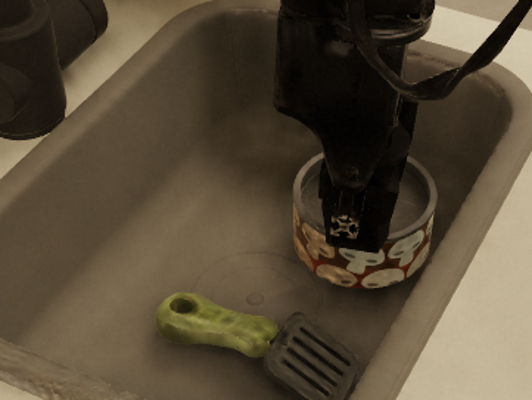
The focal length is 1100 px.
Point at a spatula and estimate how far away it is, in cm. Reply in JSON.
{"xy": [322, 384], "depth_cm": 44.9}
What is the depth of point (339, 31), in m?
0.386
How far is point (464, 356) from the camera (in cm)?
38.5
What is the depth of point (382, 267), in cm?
48.7
